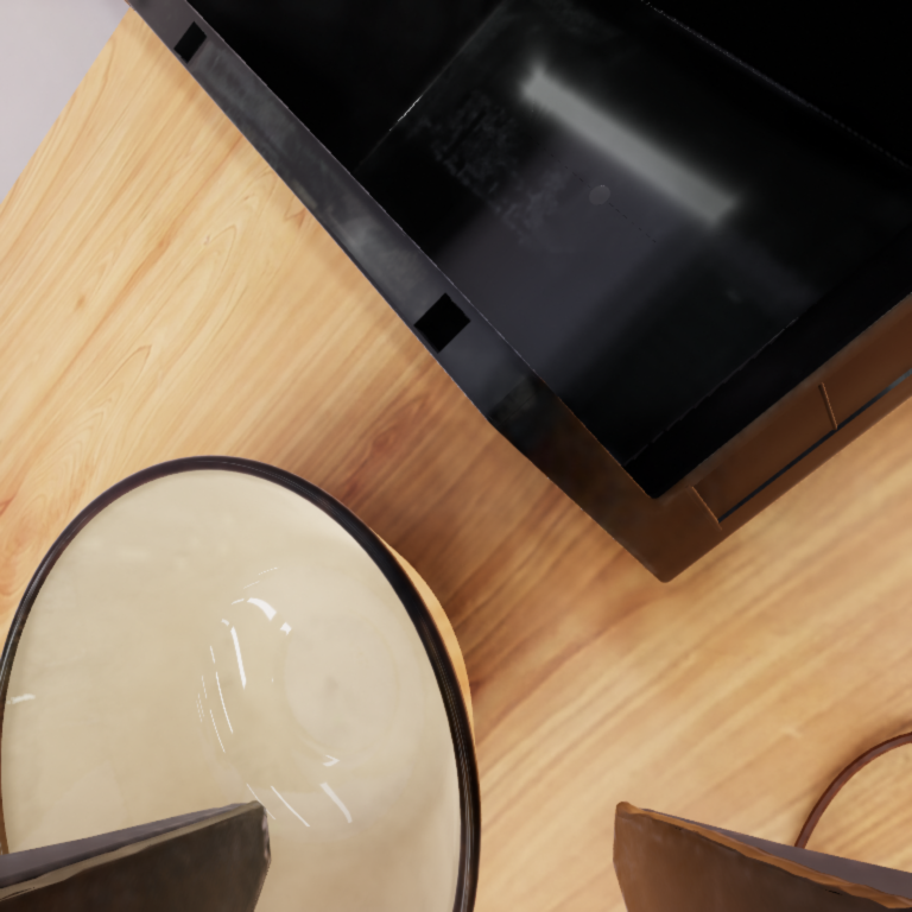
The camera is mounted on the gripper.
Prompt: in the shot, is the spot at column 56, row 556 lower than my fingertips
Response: Nope.

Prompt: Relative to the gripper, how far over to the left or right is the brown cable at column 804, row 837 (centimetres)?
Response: right 8.5

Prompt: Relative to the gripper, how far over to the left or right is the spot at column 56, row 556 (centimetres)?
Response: left 9.7

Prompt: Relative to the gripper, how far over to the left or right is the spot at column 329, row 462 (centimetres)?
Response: left 4.2

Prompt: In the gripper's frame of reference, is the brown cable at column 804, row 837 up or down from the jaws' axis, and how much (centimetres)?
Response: down 3.6

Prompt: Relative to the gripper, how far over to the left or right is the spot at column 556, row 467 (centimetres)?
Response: right 1.9

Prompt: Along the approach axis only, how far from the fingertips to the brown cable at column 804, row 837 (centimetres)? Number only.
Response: 2.3

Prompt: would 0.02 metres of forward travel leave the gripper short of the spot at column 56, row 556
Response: Yep.

